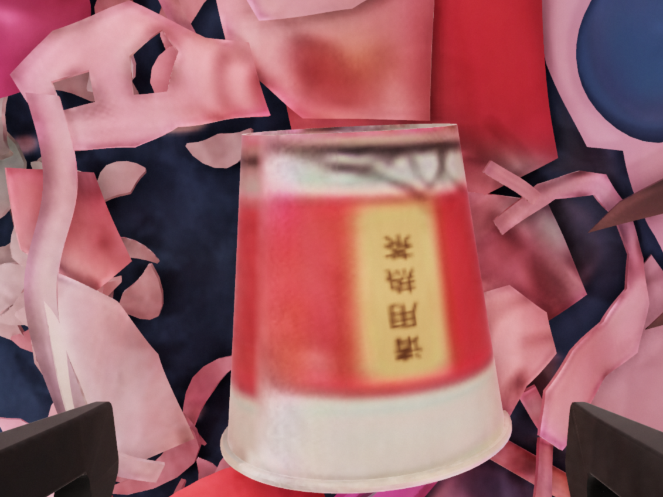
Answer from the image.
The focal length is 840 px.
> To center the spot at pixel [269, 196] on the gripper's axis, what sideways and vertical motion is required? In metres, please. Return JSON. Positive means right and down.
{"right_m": -0.019, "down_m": -0.028}
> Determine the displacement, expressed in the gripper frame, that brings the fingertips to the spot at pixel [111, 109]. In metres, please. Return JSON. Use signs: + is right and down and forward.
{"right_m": -0.060, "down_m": -0.044, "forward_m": 0.078}
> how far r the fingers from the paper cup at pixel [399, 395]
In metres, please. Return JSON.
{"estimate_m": 0.042}
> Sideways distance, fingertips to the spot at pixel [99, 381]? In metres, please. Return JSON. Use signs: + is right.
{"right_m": -0.070}
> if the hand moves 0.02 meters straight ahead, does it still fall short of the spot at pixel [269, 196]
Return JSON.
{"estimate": true}
